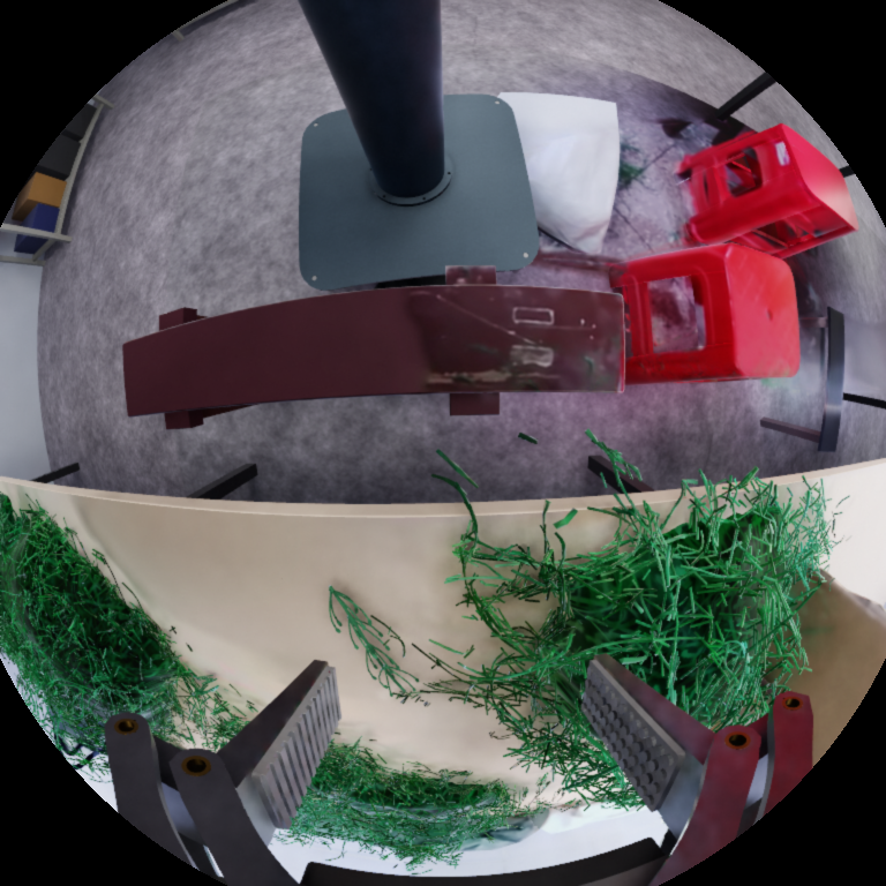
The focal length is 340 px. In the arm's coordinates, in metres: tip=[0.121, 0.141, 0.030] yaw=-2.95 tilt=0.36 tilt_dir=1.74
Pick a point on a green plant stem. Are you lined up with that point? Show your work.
Green plant stem: at (351, 618)
Where the gripper would land: (455, 551)
Offset right in the image ≈ -0.067 m
Offset up in the image ≈ -0.052 m
Image right, in the arm's axes = (cos(yaw), sin(yaw)) = (cos(-2.95), sin(-2.95)) = (-0.982, -0.190)
Image up, in the arm's axes = (-sin(yaw), cos(yaw)) = (0.190, -0.982)
Move = offset right × image right + offset up × image up = -0.067 × (-0.982, -0.190) + (-0.052) × (0.190, -0.982) = (0.056, 0.064) m
New position = tip + move = (0.121, 0.141) + (0.056, 0.064) = (0.177, 0.205) m
Distance to move = √(0.056² + 0.064²) = 0.085 m
Lined up (within 0.02 m)? 0.085 ≥ 0.02, so no
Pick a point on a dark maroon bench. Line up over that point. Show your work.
Dark maroon bench: at (316, 350)
Where the gripper would land: (455, 551)
Offset right in the image ≈ -0.179 m
Offset up in the image ≈ 0.132 m
Image right, in the arm's axes = (cos(yaw), sin(yaw)) = (cos(-2.95), sin(-2.95)) = (-0.982, -0.190)
Image up, in the arm's axes = (-sin(yaw), cos(yaw)) = (0.190, -0.982)
Move = offset right × image right + offset up × image up = -0.179 × (-0.982, -0.190) + 0.132 × (0.190, -0.982) = (0.201, -0.096) m
New position = tip + move = (0.121, 0.141) + (0.201, -0.096) = (0.322, 0.045) m
Distance to move = √(0.201² + (-0.096)²) = 0.223 m
Lined up before the move (within 0.02 m)? 0.223 ≥ 0.02, so no
